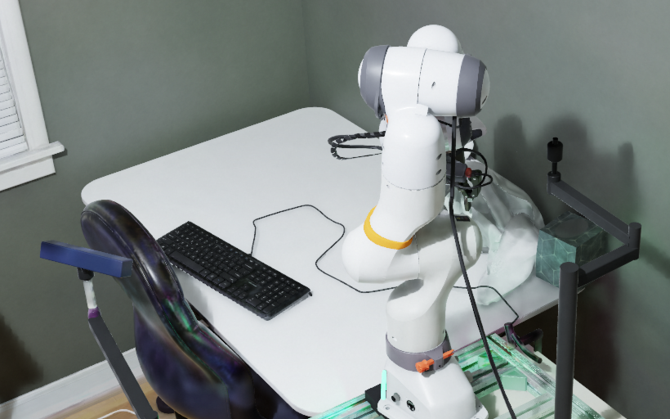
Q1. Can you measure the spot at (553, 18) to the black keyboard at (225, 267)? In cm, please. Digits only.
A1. 94

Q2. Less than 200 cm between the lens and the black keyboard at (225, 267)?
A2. Nope

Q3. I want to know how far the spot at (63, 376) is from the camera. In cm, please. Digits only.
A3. 355

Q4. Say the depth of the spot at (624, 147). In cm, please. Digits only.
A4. 254

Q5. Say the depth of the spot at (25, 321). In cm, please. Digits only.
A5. 340

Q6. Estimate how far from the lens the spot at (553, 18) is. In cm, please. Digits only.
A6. 258

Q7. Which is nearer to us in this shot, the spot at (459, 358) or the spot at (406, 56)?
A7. spot at (406, 56)

